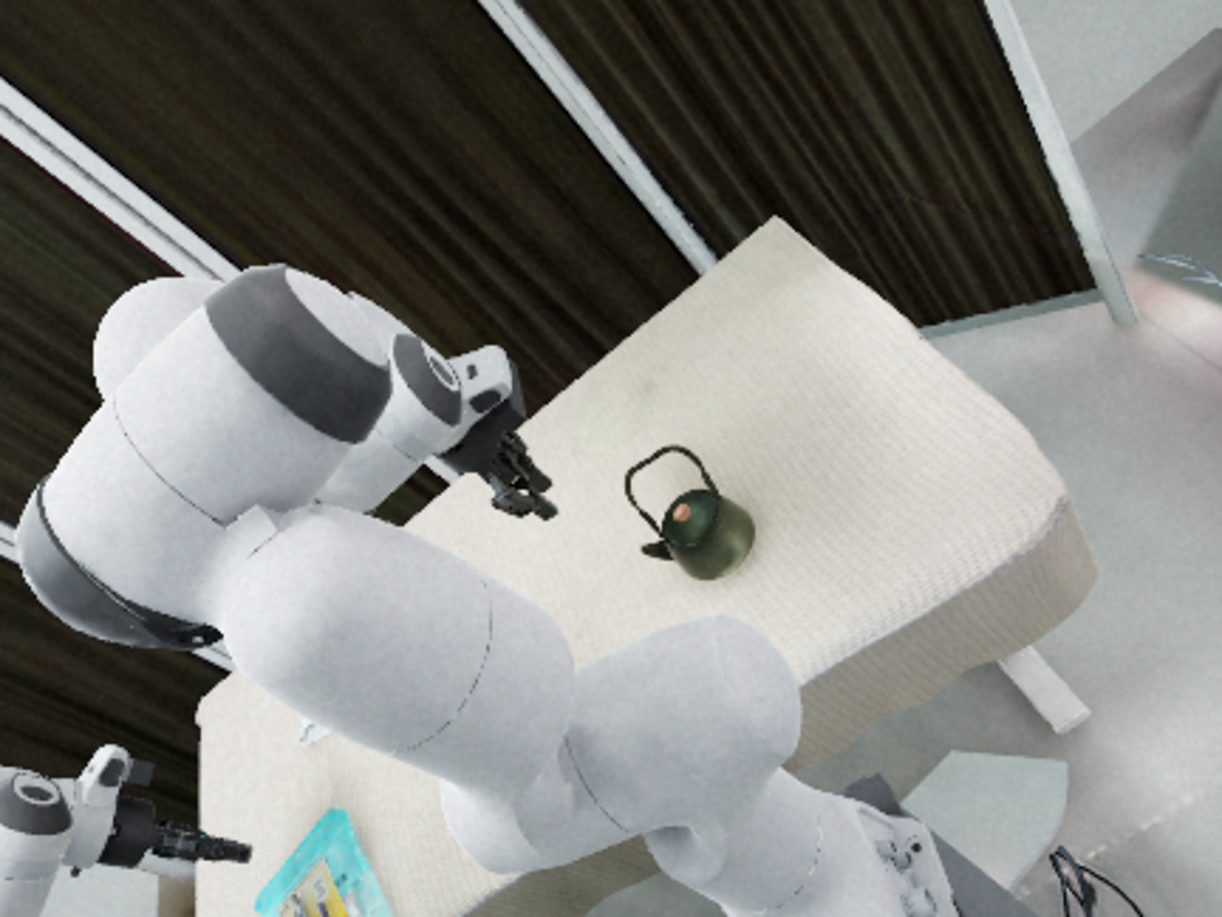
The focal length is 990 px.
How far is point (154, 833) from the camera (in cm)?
112.0
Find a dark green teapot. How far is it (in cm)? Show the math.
Location: (680, 525)
Edge pixels: (670, 537), (712, 495)
Size in the image = √((712 − 670)² + (537 − 495)²) = 59 px
Real size ≈ 6.4 cm
Depth = focal length × real size / size in the image = 990 × 6.4 / 59 = 107.4 cm
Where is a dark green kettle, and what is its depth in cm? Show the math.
Location: (731, 539)
Edge pixels: (633, 464), (732, 574)
Size in the image = √((732 − 633)² + (574 − 464)²) = 148 px
Real size ≈ 16.0 cm
Depth = focal length × real size / size in the image = 990 × 16.0 / 148 = 107.0 cm
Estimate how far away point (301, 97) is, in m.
1.433
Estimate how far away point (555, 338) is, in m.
1.786
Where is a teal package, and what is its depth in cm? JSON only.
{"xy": [332, 839], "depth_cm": 126.8}
